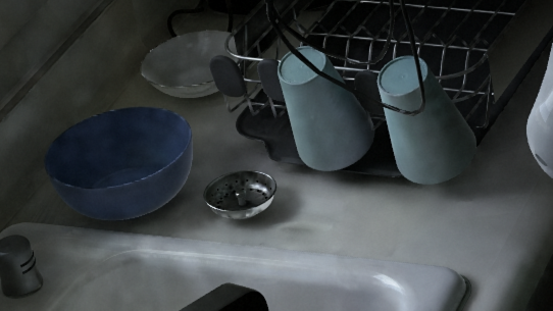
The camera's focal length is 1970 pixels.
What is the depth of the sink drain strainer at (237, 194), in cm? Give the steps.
Actual size ~ 7.7 cm
Opposite edges: (203, 194), (273, 194)
Apparent size = 273 - 203 = 70 px
Distance = focal length * actual size / apparent size = 1970 * 7.7 / 70 = 216.7 cm
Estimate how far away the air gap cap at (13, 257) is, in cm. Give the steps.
Actual size ~ 6.7 cm
Opposite edges: (6, 236), (26, 296)
Apparent size = sqrt((26 - 6)**2 + (296 - 236)**2) = 63 px
Distance = focal length * actual size / apparent size = 1970 * 6.7 / 63 = 209.5 cm
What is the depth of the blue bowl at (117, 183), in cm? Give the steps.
Actual size ~ 16.1 cm
Opposite edges: (54, 187), (192, 141)
Apparent size = sqrt((192 - 54)**2 + (187 - 141)**2) = 145 px
Distance = focal length * actual size / apparent size = 1970 * 16.1 / 145 = 218.7 cm
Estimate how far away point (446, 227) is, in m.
2.07
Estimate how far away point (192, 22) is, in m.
2.57
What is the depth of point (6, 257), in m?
2.07
